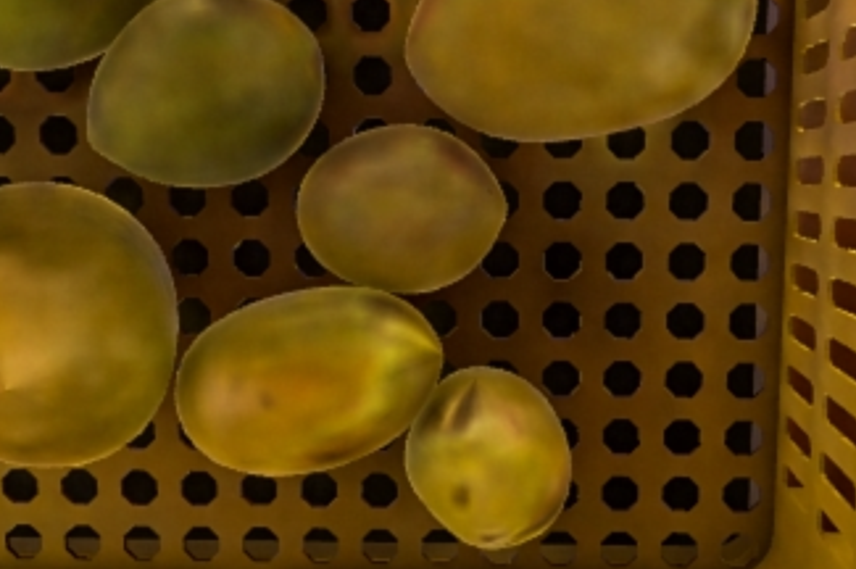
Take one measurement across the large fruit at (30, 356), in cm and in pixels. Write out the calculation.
Real size ≈ 7.4 cm
Edge pixels: (30, 182), (30, 466)
Size in pixels = 466 - 182 = 284 px
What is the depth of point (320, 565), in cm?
28.7
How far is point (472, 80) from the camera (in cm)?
21.8
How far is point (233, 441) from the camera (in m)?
0.236
